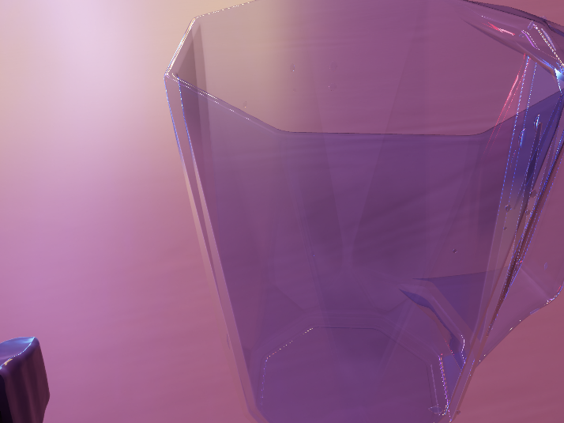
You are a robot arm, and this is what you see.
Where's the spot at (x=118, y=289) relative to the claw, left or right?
left
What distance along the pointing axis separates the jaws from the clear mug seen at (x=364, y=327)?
around 0.038 m
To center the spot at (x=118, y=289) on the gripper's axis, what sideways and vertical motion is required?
left by 0.076 m, down by 0.054 m
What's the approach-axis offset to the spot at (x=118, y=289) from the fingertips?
around 0.133 m
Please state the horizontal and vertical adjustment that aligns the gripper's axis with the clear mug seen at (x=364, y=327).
right by 0.001 m, down by 0.015 m
